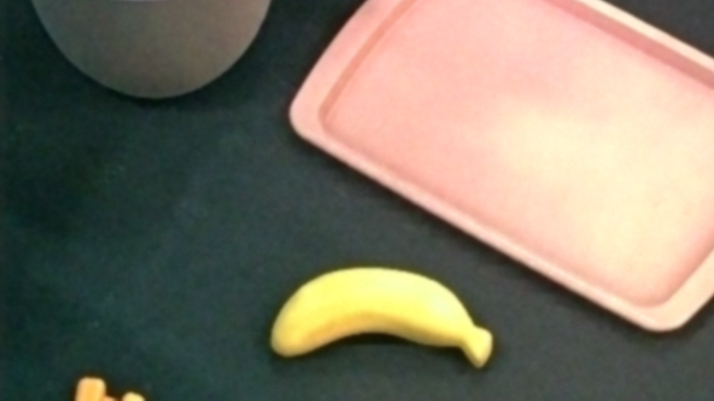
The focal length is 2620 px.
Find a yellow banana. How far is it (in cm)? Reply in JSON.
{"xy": [397, 313], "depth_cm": 114.7}
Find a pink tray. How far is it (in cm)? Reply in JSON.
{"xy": [525, 142], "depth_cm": 123.8}
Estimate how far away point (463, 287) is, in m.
1.19
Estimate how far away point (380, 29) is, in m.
1.27
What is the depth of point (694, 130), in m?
1.25
